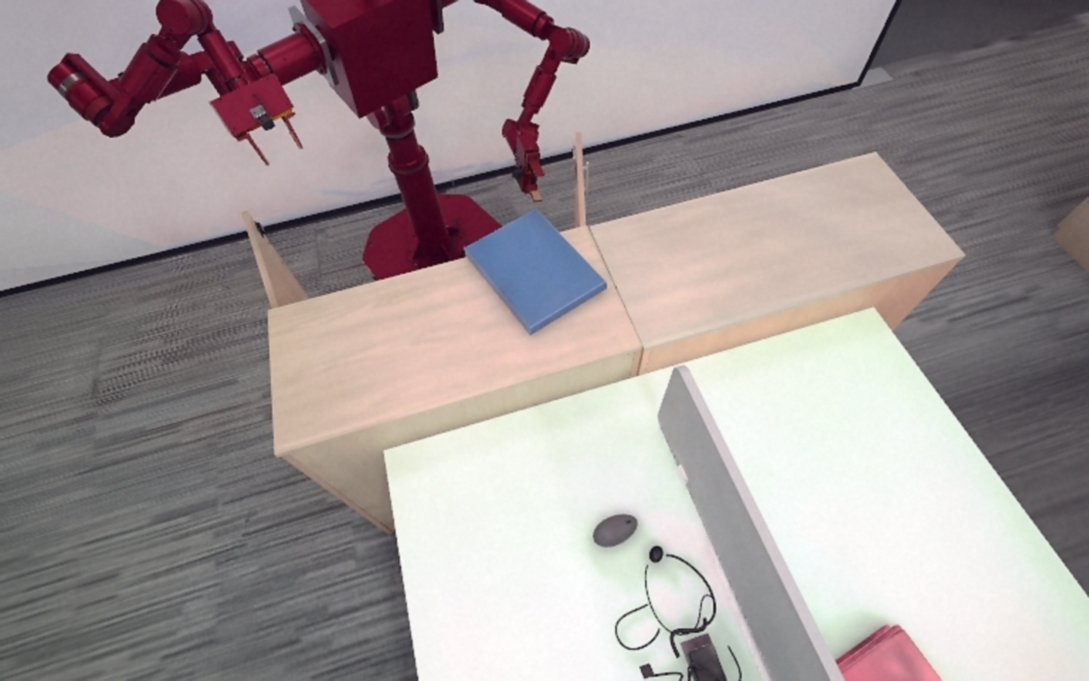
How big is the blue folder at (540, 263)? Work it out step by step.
True size ≈ 24.5 cm
Edge pixels: (499, 297), (568, 241)
Apparent size = √((568 − 499)² + (297 − 241)²) = 89 px
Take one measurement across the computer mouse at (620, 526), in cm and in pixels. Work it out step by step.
True size ≈ 10.9 cm
Edge pixels: (594, 540), (636, 519)
Apparent size = √((636 − 594)² + (540 − 519)²) = 47 px
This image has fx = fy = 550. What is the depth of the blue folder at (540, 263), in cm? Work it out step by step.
Distance from the camera = focal length × true size ÷ apparent size = 550 × 24.5 ÷ 89 = 151.4 cm
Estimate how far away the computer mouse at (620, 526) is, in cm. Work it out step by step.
Distance from the camera = focal length × true size ÷ apparent size = 550 × 10.9 ÷ 47 = 127.6 cm
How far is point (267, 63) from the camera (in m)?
1.382
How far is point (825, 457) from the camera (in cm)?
134.2
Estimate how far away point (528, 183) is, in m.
1.609
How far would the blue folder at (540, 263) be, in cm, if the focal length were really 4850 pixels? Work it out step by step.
Distance from the camera = focal length × true size ÷ apparent size = 4850 × 24.5 ÷ 89 = 1335.1 cm
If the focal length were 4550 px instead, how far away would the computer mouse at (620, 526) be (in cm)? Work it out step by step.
Distance from the camera = focal length × true size ÷ apparent size = 4550 × 10.9 ÷ 47 = 1055.2 cm
